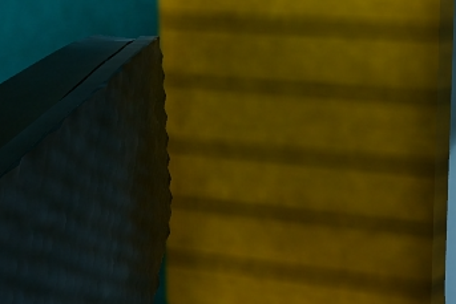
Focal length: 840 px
Lateral offset direction of point (x=197, y=82) relative to the TCP: left or right?
left
How far ahead along the tool axis is point (x=197, y=82) from the TCP (centimeters)?
1.5
